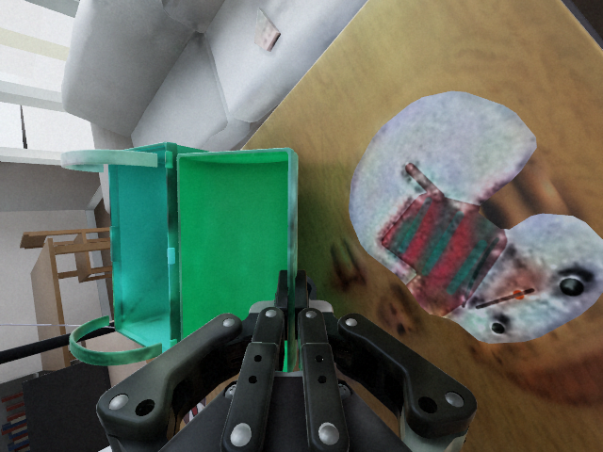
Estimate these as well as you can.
Out of point <480, 441> and point <99, 12>, which is closer in? Point <480, 441>.
Out of point <523, 259> and point <79, 91>, which is closer in? Point <523, 259>.
Depth reading at point <531, 88>? [centimetres] 11.9 centimetres.
What's the depth to point <510, 155>? [centimetres] 12.5 centimetres.
Point <386, 375> — depth? [centimetres] 12.3 centimetres.
Tell me the distance between point <386, 375> and point <480, 441>. [centimetres] 6.3 centimetres.
